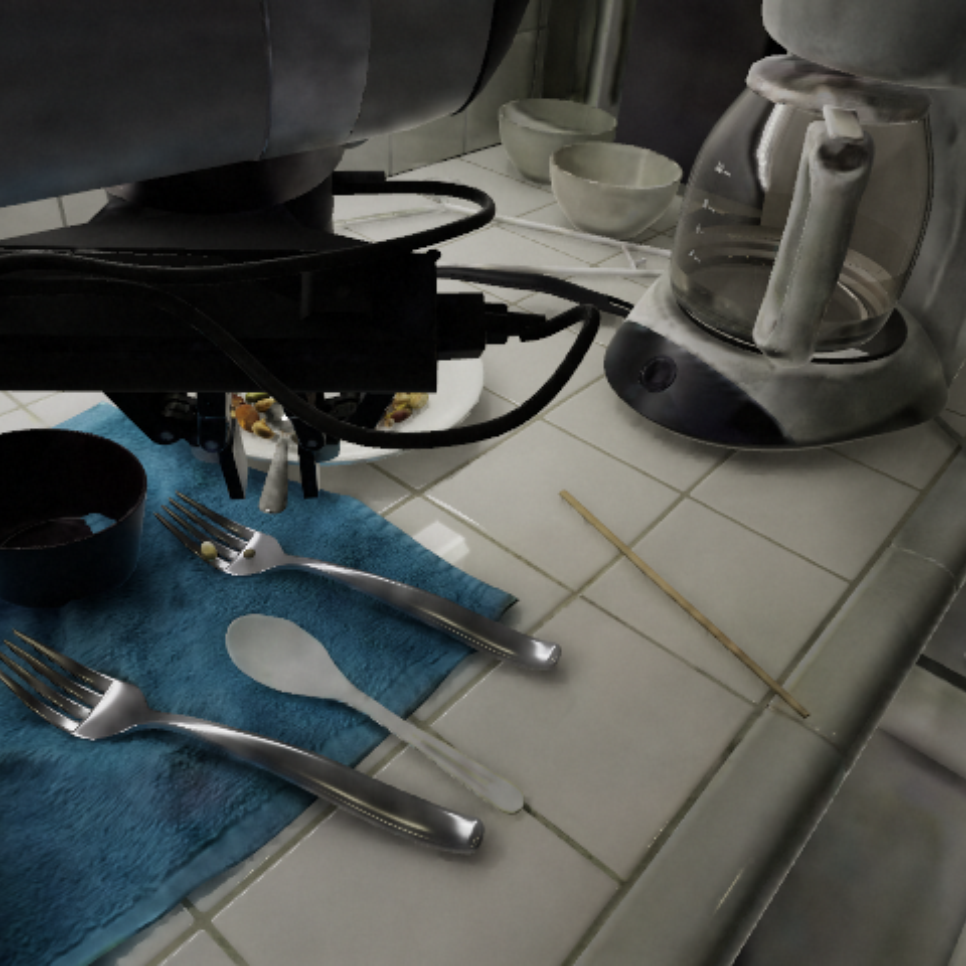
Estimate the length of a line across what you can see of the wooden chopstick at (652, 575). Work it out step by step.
Actual span: about 17.8 cm
Edges: (560, 491), (807, 716)
Apparent span = sqrt((807 - 560)^2 + (716 - 491)^2) = 334 px
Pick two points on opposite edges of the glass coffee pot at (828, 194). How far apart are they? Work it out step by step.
Actual span: about 13.9 cm
Edges: (686, 185), (921, 245)
Apparent span = sqrt((921 - 686)^2 + (245 - 185)^2) = 243 px
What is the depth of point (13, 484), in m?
0.433
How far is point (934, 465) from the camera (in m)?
0.559
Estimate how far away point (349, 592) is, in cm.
42.4
